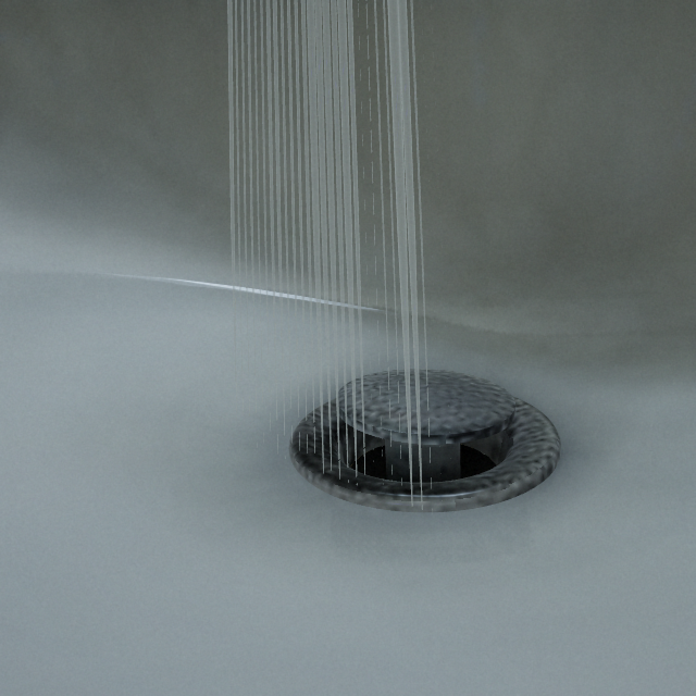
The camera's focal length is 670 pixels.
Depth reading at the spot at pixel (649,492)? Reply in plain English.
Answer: The depth of the spot at pixel (649,492) is 4.3 in.
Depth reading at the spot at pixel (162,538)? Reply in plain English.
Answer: The depth of the spot at pixel (162,538) is 4.0 in.
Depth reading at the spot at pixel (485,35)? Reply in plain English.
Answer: The depth of the spot at pixel (485,35) is 7.5 in.
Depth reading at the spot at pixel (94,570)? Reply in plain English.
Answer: The depth of the spot at pixel (94,570) is 3.7 in.
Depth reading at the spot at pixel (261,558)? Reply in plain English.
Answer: The depth of the spot at pixel (261,558) is 3.8 in.
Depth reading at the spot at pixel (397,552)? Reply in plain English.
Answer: The depth of the spot at pixel (397,552) is 3.9 in.
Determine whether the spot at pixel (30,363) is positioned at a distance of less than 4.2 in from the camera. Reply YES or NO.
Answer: NO
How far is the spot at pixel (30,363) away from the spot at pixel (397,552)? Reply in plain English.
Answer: The estimated distance from the spot at pixel (397,552) to the spot at pixel (30,363) is 4.5 in.
